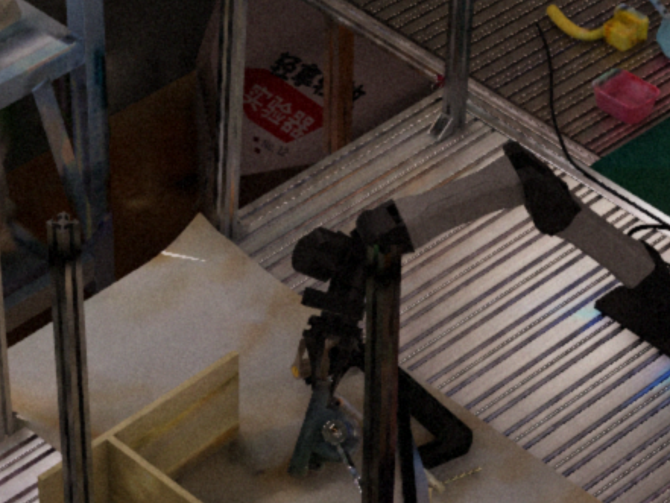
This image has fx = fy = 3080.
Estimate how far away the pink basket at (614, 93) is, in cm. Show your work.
Real span ≈ 11.1 cm
Edges: (593, 80), (651, 109)
Span in pixels = √((651 - 593)² + (109 - 80)²) = 65 px
Depth = focal length × real span / span in pixels = 3080 × 11.1 / 65 = 526.0 cm
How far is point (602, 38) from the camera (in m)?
5.41
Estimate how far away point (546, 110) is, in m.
5.26
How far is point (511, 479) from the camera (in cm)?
452.1
